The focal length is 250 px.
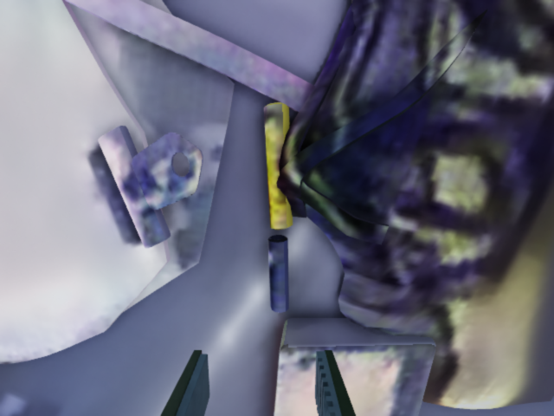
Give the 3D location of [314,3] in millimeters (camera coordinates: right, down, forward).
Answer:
(20, -109, 132)

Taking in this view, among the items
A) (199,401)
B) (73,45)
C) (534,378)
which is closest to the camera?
(199,401)

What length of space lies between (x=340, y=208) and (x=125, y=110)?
0.129 meters

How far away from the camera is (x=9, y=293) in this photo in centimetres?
15.6

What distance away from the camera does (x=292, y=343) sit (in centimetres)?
14.7

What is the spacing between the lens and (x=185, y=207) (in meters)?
0.151

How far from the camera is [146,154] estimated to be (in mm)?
130

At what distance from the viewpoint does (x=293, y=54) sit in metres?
0.136

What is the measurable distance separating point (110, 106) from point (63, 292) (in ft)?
0.392

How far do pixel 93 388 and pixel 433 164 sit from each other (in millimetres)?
269

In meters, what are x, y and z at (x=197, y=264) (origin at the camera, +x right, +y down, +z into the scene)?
(-0.052, 0.037, 0.161)

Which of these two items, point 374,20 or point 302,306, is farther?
point 302,306

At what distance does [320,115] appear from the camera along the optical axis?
13.0 centimetres

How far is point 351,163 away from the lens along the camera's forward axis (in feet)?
0.425

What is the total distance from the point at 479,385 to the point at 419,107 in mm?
185

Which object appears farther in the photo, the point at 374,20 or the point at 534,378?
the point at 534,378

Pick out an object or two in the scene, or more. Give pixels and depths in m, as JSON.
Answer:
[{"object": "yellow marker pen", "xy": [278, 128], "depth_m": 0.134}, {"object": "long thin strip", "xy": [241, 64], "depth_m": 0.130}]

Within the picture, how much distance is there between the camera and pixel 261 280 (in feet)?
0.538
